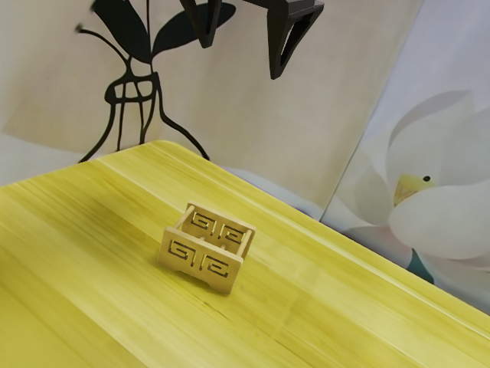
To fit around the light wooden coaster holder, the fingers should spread 10cm.
